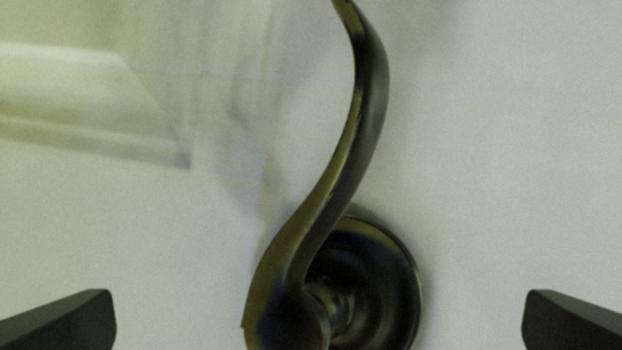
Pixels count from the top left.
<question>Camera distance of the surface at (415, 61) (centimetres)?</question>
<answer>approx. 20.2 centimetres</answer>
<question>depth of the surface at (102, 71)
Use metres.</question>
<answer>approx. 0.257 metres</answer>
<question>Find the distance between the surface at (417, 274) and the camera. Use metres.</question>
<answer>approx. 0.196 metres</answer>
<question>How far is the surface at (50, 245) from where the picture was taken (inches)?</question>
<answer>approx. 10.2 inches</answer>
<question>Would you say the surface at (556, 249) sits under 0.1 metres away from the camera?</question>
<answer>no</answer>
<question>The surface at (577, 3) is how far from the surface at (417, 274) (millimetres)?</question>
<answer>approx. 106 millimetres</answer>
